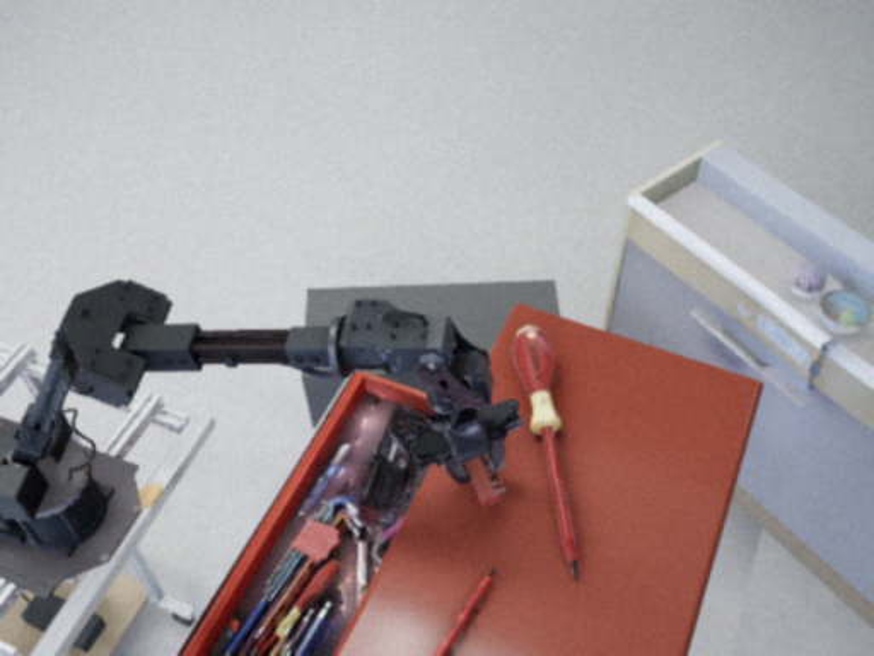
Question: At what distance from the camera does the pale purple rounded toy @ x=809, y=286 appear (centimetres)? Just the number.
Answer: 163.4

Question: At what distance from the camera does the open tool drawer appear (centimetres)? Just the number.
Answer: 95.9

Question: At what distance from the camera does the red bit holder @ x=477, y=480 appear (centimetres)? Just the number.
Answer: 84.0

Question: Hey, how wide's the pale purple rounded toy @ x=809, y=286 (centimetres)? Just the number.
Answer: 6.2

